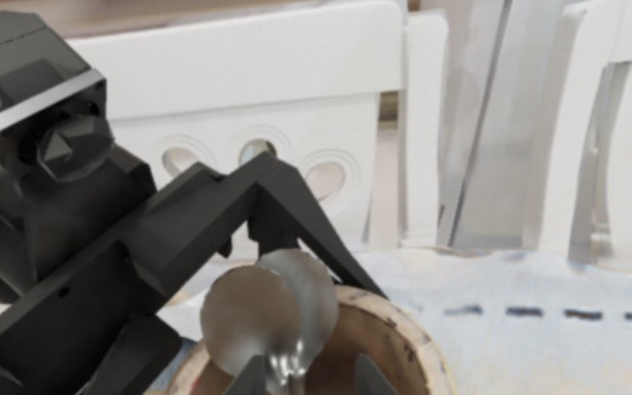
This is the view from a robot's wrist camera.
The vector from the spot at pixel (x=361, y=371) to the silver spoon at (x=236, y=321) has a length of 0.058 m.
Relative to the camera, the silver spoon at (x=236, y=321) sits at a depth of 0.134 m.
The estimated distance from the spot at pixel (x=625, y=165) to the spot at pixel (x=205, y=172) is 0.371 m.
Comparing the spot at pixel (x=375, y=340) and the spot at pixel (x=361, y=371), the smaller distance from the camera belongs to the spot at pixel (x=361, y=371).
